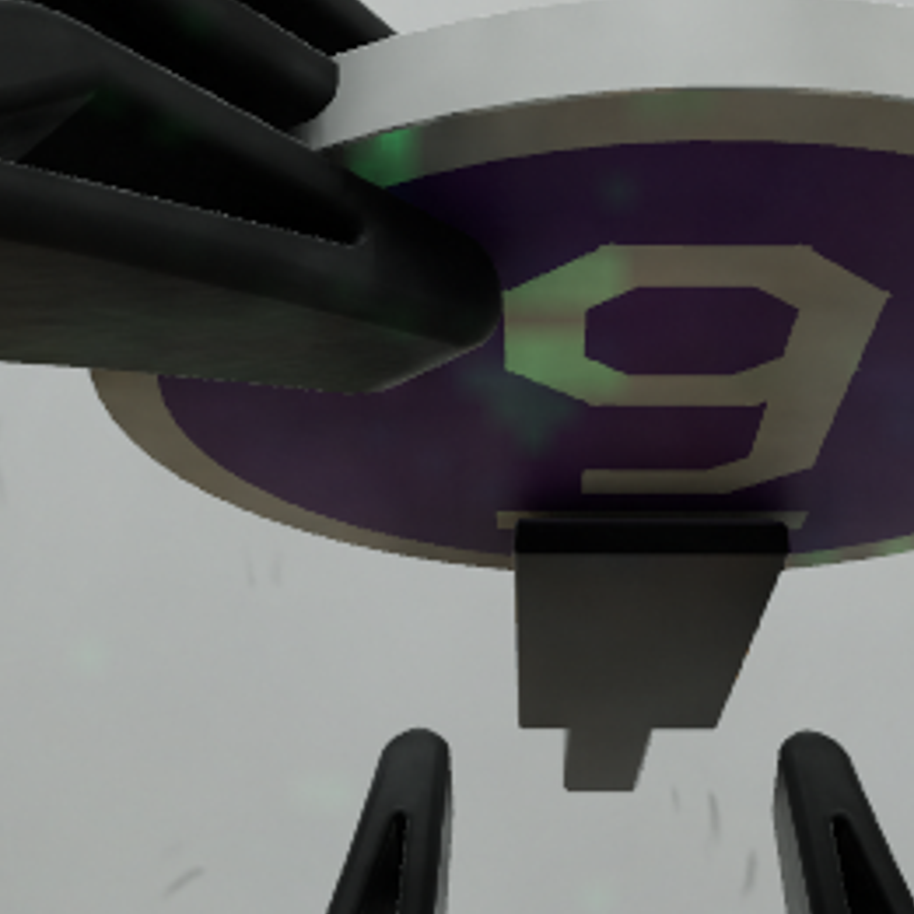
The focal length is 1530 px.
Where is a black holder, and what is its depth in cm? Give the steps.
Location: (677, 628)
Opposite edges: (515, 654), (749, 654)
Size in pixels = 749 − 515 = 234 px
Physical size ≈ 1.7 cm
Distance = focal length × physical size ÷ size in pixels = 1530 × 1.7 ÷ 234 = 11.1 cm
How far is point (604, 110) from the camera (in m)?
0.058
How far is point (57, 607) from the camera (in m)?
0.511
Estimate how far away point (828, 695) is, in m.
0.529
